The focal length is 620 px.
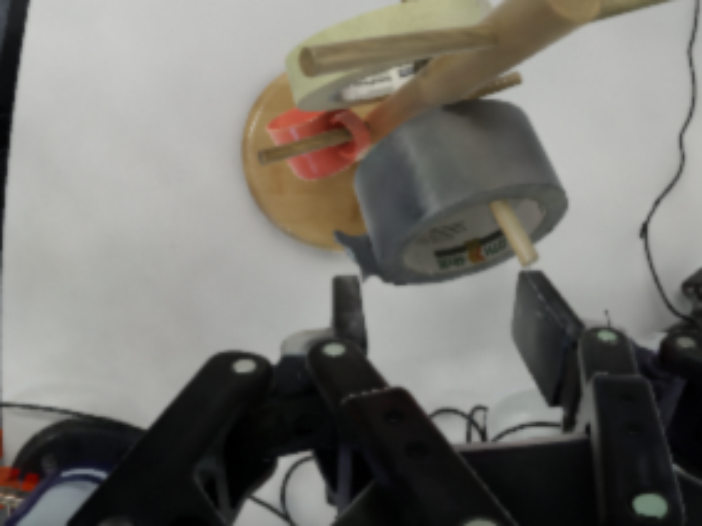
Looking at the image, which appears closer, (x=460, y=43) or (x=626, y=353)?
(x=626, y=353)

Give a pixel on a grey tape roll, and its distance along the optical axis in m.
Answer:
[502, 157], 0.267 m

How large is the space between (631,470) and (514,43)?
155 mm

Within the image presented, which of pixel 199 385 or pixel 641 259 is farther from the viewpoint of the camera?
pixel 641 259

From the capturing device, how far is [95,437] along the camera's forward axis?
44.9cm

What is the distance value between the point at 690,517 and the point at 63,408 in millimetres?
483

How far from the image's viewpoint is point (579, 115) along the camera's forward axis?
558mm

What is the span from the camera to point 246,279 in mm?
492

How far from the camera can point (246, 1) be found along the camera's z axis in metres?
0.485

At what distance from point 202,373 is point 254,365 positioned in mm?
10

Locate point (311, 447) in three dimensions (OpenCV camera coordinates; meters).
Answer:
(-0.008, 0.039, 0.126)

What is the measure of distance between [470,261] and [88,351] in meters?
0.312

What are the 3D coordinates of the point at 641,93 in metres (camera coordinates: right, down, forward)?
(0.304, -0.168, 0.575)

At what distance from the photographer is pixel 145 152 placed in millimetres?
471

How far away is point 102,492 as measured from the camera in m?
0.083

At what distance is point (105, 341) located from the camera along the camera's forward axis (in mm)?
467

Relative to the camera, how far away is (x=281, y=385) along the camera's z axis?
12.2 centimetres

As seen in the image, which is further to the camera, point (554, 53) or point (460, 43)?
point (554, 53)
